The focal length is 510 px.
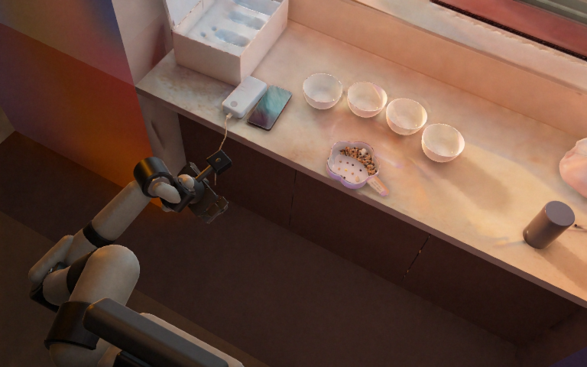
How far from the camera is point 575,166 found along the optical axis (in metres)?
1.400

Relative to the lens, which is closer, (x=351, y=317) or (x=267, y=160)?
(x=267, y=160)

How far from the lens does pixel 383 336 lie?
6.304 ft

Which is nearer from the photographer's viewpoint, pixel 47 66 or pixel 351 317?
pixel 47 66

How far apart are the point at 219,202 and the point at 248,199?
929 mm

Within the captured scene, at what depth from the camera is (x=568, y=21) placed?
156.4 cm

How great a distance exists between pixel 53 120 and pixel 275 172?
37.03 inches

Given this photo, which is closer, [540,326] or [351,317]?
[540,326]

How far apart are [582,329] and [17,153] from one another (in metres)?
2.268

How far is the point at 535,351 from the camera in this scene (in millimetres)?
1738

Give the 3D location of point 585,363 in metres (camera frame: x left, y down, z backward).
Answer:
(-0.833, 0.514, -1.463)

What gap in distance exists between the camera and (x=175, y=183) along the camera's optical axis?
100.7 centimetres

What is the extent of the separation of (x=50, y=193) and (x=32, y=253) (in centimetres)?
27.7

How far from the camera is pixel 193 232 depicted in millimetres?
2108

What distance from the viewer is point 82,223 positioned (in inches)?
82.48

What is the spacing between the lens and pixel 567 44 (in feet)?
4.928

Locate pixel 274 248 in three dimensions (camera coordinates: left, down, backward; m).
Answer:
(0.076, 0.267, -2.091)
